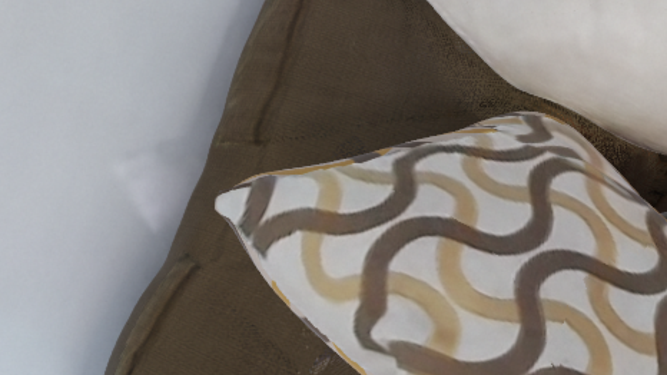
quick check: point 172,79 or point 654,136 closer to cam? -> Point 654,136.
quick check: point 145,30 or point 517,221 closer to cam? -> Point 517,221.
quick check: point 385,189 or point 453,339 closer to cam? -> Point 453,339.
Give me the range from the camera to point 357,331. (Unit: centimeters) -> 68.9cm.
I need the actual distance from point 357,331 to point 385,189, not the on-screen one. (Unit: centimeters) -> 12.1cm.
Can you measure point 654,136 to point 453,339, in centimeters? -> 43.6cm.
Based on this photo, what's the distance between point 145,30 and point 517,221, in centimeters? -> 68.5cm.
